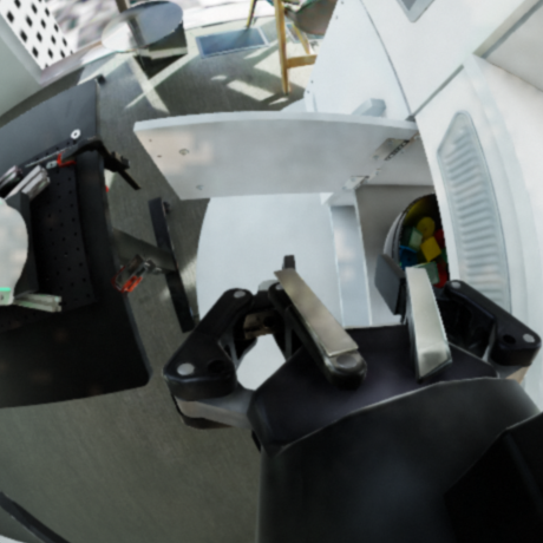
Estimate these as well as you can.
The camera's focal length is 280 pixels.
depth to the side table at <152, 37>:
901 millimeters
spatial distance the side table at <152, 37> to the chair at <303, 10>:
714 millimeters
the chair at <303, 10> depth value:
803 millimeters
